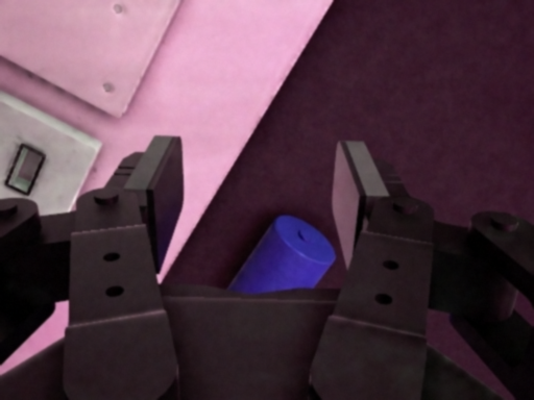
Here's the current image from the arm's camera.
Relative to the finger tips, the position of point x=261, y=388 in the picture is lower.
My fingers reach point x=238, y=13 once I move 1 cm to the left, 3 cm up and 8 cm forward.
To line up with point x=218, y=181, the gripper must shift left.
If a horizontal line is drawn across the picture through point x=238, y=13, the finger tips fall below it.
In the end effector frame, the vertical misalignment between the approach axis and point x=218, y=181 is 4 cm down.
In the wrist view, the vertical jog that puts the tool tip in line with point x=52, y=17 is 3 cm up.
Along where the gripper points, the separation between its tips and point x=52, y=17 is 7 cm.
